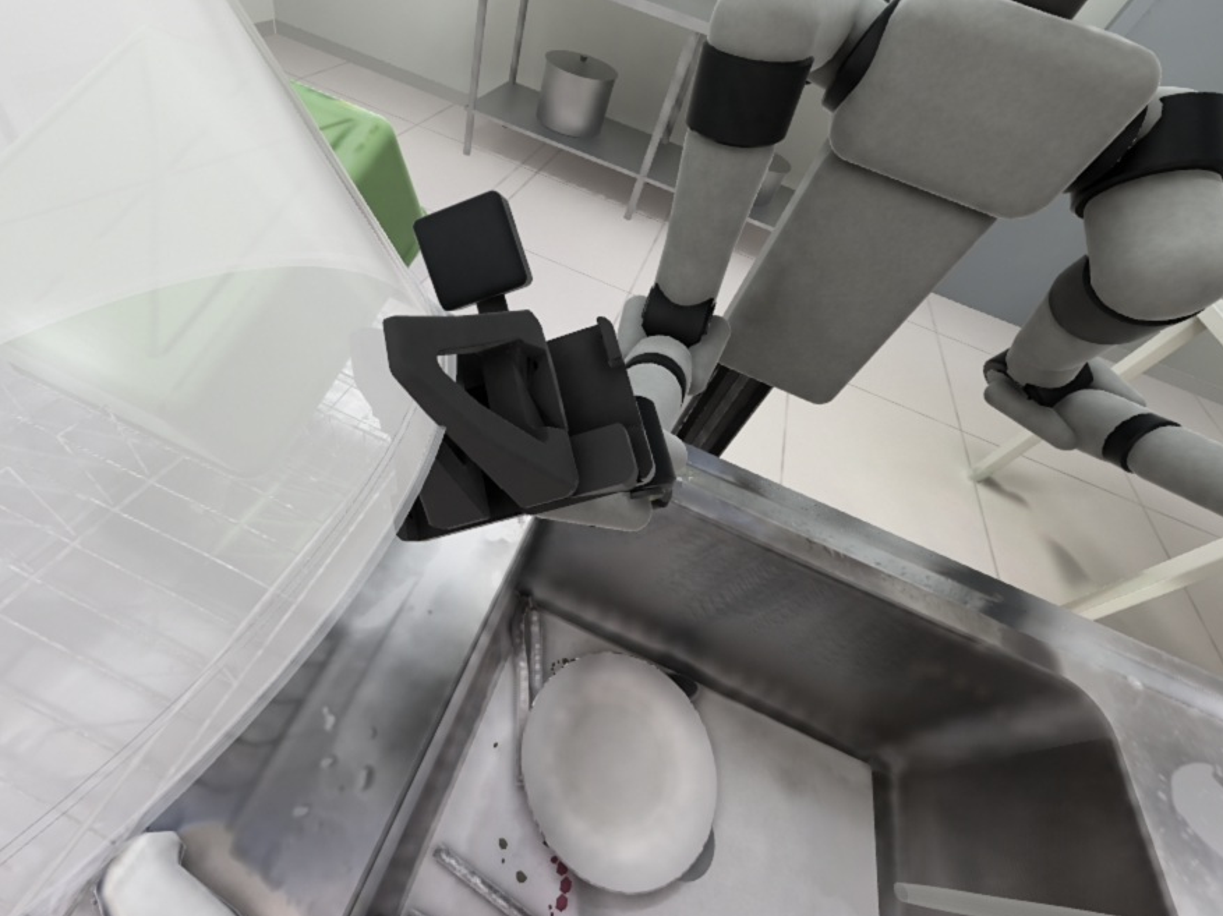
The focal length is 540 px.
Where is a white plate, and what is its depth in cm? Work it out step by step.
Location: (618, 816)
Endpoints: (521, 773), (716, 773)
Size in pixels = 716 − 521 = 195 px
Physical size ≈ 22.5 cm
Depth = focal length × physical size ÷ size in pixels = 540 × 22.5 ÷ 195 = 62.3 cm
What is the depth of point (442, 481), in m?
0.158
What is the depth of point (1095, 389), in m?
0.622
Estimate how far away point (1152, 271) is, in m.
0.412
